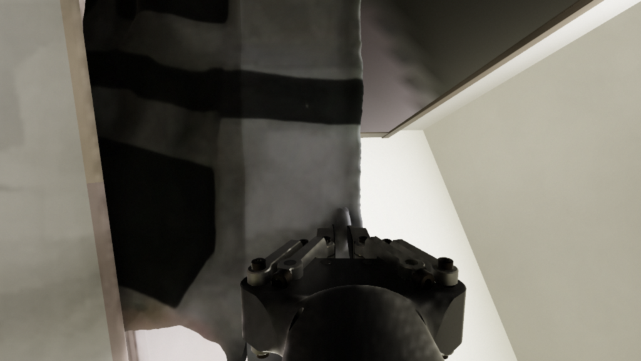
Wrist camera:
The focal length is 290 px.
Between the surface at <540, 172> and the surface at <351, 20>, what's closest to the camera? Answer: The surface at <351, 20> is closer.
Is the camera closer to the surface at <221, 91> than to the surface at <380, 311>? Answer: Nope
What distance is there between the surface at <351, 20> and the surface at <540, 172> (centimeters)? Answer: Estimated: 197.4 cm.
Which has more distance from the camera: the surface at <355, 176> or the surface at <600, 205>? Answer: Looks like the surface at <600, 205>.
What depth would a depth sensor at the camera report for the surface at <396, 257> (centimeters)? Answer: Estimated at 13.1 cm.
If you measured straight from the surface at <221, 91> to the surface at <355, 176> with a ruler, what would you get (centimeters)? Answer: Roughly 12.0 cm in a straight line.
